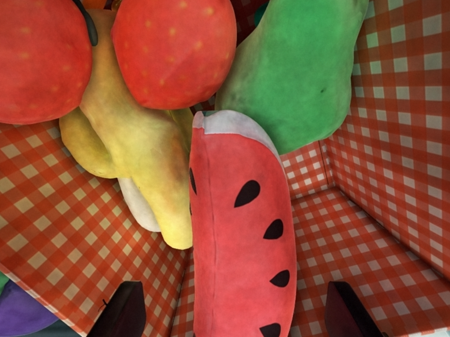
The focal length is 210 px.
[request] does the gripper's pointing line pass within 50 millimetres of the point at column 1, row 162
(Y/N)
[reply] N
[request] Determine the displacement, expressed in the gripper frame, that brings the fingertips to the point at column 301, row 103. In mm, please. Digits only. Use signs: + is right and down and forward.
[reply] (26, -74, 10)
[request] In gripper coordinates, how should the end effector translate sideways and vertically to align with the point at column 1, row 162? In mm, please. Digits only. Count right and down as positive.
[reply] (-96, -51)
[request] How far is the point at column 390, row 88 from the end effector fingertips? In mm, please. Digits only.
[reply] 103
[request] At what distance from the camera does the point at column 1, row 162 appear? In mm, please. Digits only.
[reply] 88
